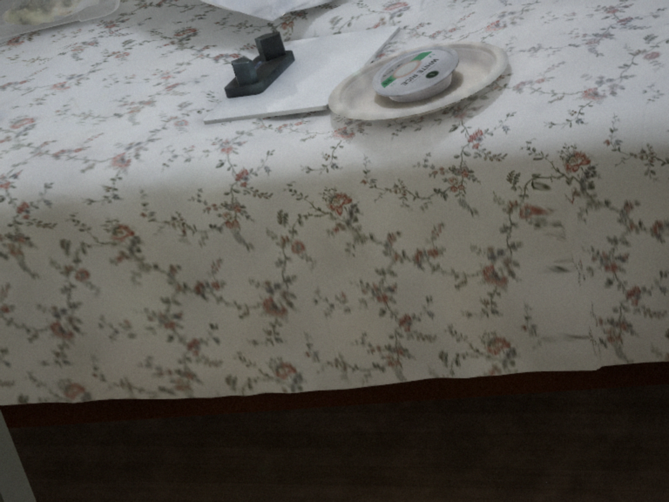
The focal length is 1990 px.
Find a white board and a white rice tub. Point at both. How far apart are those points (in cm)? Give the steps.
White board: at (277, 84), depth ≈ 292.2 cm
White rice tub: at (412, 69), depth ≈ 275.4 cm
Gap in the image plane ≈ 19.2 cm
Depth gap = 292.2 - 275.4 = 16.8 cm
Distance = √(gap in the image plane² + depth gap²) = √(19.2² + 16.8²) = 25.5 cm
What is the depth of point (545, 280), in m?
2.701
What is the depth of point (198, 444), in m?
3.589
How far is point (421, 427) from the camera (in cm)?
346.9
